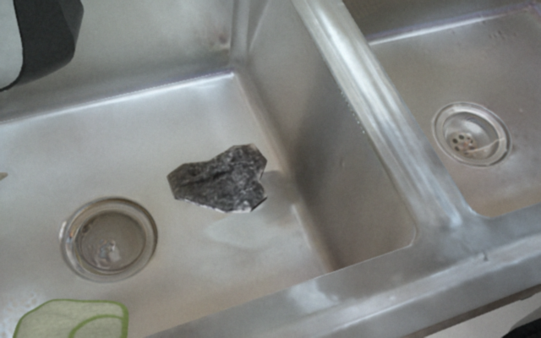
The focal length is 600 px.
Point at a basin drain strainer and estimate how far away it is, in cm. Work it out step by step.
Pixel: (124, 234)
Opposite edges: (87, 264), (136, 215)
Span in the image = √((136 - 87)² + (264 - 215)²) = 69 px
Real span ≈ 8.5 cm
Distance from the camera = focal length · real span / span in the image = 600 · 8.5 / 69 = 73.9 cm
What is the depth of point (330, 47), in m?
0.60
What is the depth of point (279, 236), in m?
0.74
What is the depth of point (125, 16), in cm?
71.1
